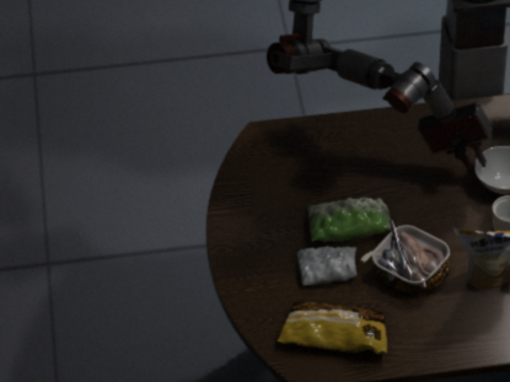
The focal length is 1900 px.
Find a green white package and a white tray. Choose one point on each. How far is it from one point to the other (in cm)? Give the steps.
Green white package: pixel (328, 224), depth ~ 437.6 cm
White tray: pixel (419, 253), depth ~ 431.8 cm
Difference across the image ~ 21.7 cm
Depth difference = 437.6 - 431.8 = 5.8 cm
Straight-line distance = sqrt(difference across the image**2 + depth difference**2) = sqrt(21.7**2 + 5.8**2) = 22.5 cm
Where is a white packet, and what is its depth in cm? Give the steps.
Position in the image: (327, 263)
Edges: (300, 267), (355, 262)
Span in pixels = sqrt((355 - 300)**2 + (267 - 262)**2) = 55 px
Physical span ~ 12.6 cm
Distance from the camera = focal length * physical span / span in pixels = 1900 * 12.6 / 55 = 435.3 cm
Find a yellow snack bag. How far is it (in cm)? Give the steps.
Position in the image: (317, 326)
Edges: (285, 321), (385, 333)
Span in pixels = sqrt((385 - 285)**2 + (333 - 321)**2) = 101 px
Physical span ~ 22.5 cm
Distance from the camera = focal length * physical span / span in pixels = 1900 * 22.5 / 101 = 423.3 cm
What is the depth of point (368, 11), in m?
6.092
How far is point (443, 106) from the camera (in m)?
4.334
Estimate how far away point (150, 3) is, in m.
6.129
